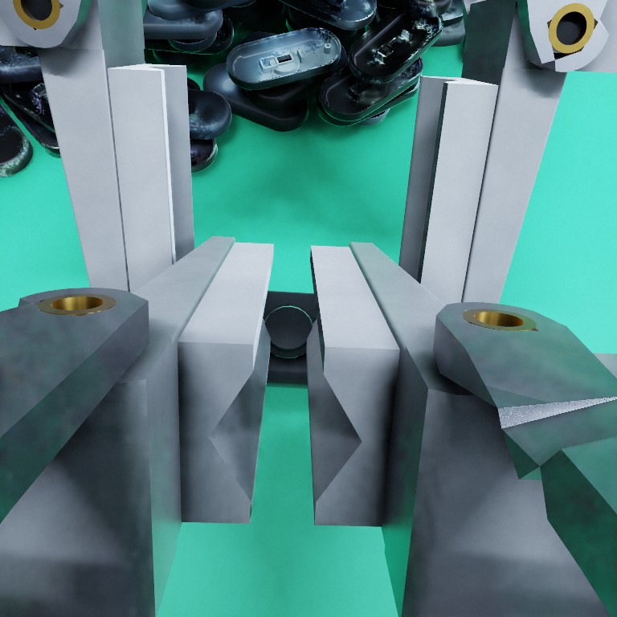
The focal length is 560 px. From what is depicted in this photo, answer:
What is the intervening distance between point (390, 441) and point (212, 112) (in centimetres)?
18.1

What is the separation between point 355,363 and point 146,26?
0.662ft

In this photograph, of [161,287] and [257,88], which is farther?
[257,88]

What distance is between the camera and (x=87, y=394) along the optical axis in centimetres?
3.6

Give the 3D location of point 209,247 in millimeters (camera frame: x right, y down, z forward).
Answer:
(-17, -10, 97)

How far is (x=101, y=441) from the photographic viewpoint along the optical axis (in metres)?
0.04

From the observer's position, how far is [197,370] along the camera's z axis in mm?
56

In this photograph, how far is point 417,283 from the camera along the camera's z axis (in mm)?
79

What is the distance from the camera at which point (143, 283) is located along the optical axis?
96mm

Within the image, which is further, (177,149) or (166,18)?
(166,18)

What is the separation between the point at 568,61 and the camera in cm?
7.6

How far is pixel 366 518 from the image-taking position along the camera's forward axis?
0.202ft

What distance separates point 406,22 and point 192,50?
0.09 m

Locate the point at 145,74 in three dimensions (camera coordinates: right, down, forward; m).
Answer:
(-0.024, -0.034, 0.082)

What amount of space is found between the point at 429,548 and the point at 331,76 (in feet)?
0.64

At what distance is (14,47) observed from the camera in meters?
0.20

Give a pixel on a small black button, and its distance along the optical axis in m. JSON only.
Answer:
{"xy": [296, 321], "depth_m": 0.112}

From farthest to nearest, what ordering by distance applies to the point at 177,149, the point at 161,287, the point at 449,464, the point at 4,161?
1. the point at 4,161
2. the point at 177,149
3. the point at 161,287
4. the point at 449,464
